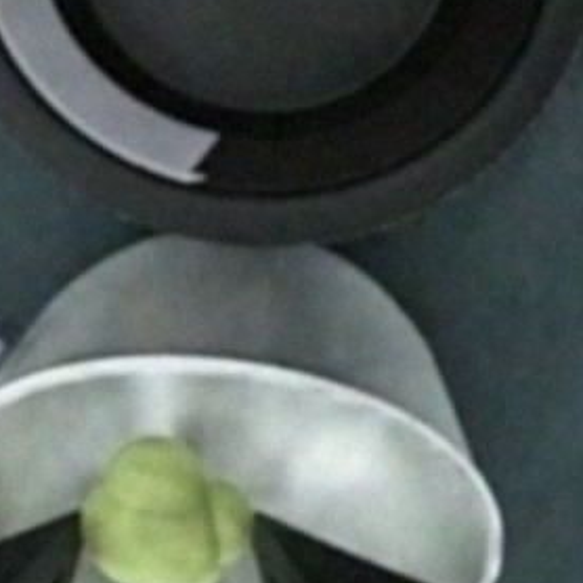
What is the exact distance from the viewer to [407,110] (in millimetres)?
104

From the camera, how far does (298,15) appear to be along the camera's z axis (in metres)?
0.114

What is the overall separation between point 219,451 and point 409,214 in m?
0.097

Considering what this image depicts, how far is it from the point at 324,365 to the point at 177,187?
0.122 feet

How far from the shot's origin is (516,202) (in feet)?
0.451

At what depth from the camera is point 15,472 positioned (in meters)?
0.137

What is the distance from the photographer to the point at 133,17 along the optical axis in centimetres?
11.3

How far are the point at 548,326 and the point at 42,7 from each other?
5.60 inches

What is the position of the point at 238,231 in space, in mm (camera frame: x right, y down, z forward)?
(-9, -10, 99)

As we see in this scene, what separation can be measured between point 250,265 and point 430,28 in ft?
0.200

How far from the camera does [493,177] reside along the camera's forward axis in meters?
0.135

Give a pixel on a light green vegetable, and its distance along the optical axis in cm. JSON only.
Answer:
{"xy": [181, 548], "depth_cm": 12.3}

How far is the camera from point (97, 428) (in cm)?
16.1

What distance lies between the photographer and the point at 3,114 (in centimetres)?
8.8

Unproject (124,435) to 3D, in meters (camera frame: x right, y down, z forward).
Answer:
(-0.046, 0.041, 0.163)
